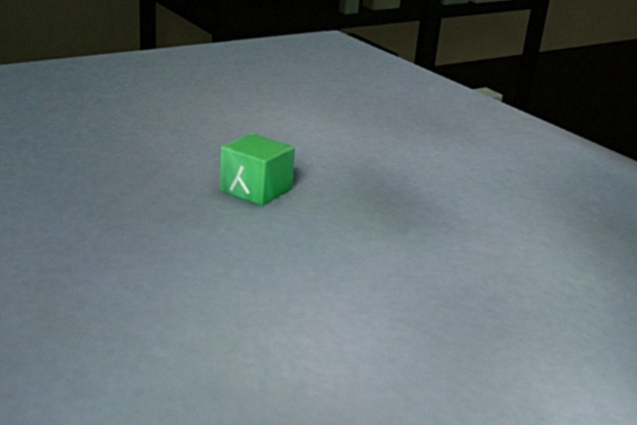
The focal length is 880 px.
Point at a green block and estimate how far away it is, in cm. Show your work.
Pixel: (260, 184)
Endpoints: (220, 166), (293, 171)
Size in pixels = √((293 − 220)² + (171 − 166)²) = 73 px
True size ≈ 4.0 cm
Distance = focal length × true size / size in pixels = 880 × 4.0 / 73 = 48.2 cm
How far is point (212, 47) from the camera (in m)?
0.717
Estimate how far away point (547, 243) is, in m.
0.446
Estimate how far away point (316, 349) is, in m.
0.354
